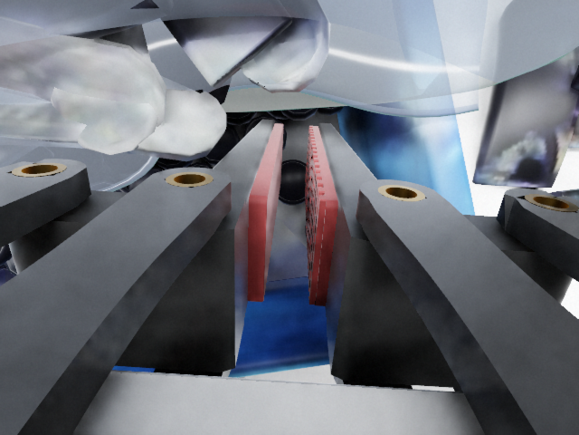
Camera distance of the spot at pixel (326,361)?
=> 4 inches
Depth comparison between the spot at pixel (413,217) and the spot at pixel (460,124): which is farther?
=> The spot at pixel (460,124)
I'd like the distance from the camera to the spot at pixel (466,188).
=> 4 inches
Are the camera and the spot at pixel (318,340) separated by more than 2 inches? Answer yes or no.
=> Yes
